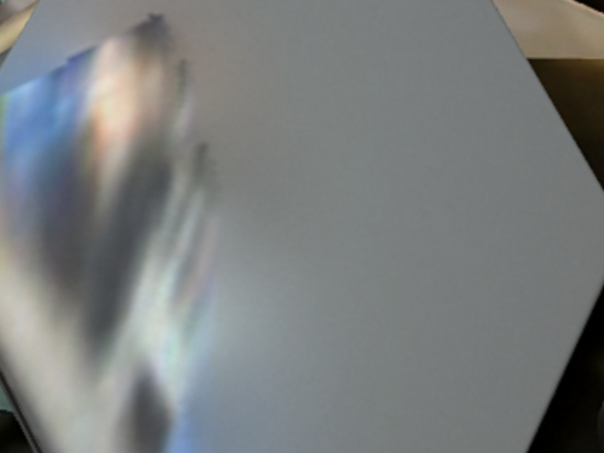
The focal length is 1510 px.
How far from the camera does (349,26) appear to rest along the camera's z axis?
280 millimetres

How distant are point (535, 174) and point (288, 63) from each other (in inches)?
1.90

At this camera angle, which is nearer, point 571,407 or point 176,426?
point 176,426

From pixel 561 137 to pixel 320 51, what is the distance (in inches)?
1.82

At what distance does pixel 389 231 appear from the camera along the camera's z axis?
0.844 ft

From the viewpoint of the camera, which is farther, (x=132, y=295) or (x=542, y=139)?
(x=542, y=139)

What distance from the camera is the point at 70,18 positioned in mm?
273

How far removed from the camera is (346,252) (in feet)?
0.83

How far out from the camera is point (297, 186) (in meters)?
0.26

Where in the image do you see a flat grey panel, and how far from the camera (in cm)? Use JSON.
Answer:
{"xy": [299, 367], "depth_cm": 24.2}

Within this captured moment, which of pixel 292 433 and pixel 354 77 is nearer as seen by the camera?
pixel 292 433

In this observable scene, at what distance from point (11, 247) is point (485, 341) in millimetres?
79

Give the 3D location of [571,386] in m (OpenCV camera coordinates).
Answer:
(0.047, 0.028, 0.268)

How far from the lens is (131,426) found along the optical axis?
233mm

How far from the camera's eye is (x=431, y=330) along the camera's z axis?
248 mm

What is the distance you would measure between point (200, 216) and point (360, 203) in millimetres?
28

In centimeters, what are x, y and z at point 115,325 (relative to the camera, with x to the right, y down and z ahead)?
(-3.0, 1.6, 24.2)

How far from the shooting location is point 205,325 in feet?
0.80
